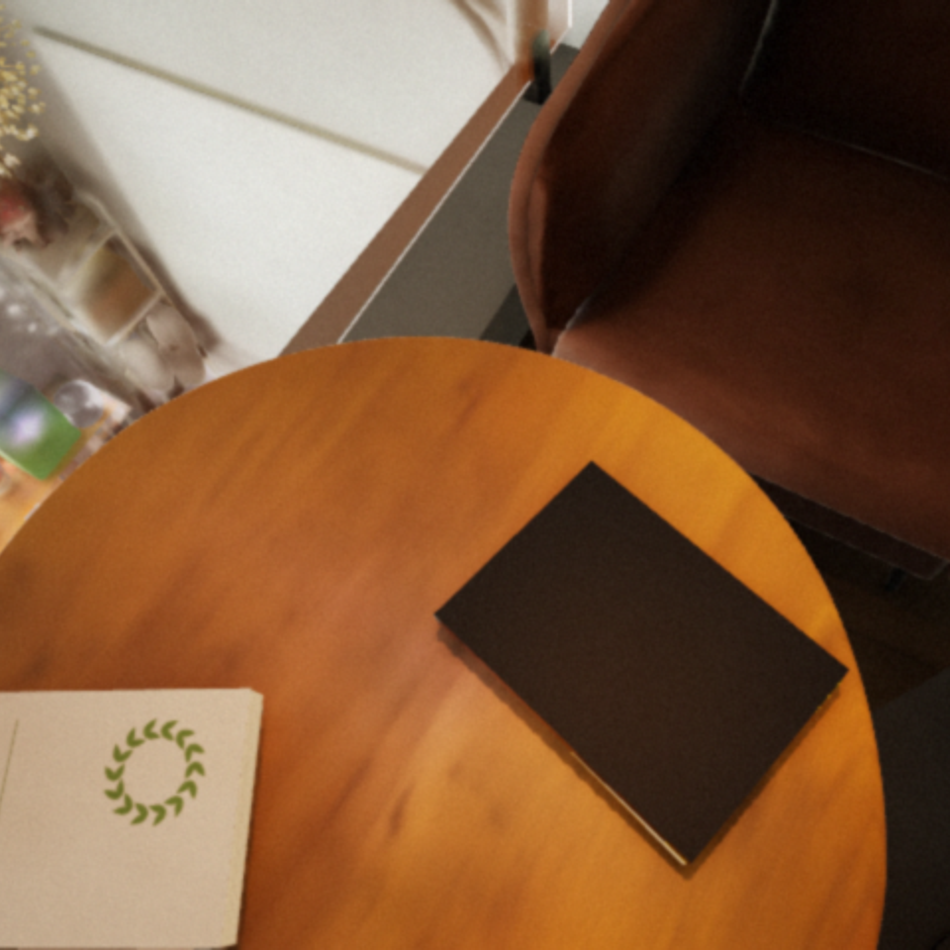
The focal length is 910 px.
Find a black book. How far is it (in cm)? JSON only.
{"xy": [662, 669], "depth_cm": 61.5}
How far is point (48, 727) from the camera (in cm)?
58.6
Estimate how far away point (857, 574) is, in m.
1.45
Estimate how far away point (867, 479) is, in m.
1.09
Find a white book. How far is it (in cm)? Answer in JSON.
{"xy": [8, 772], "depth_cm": 57.7}
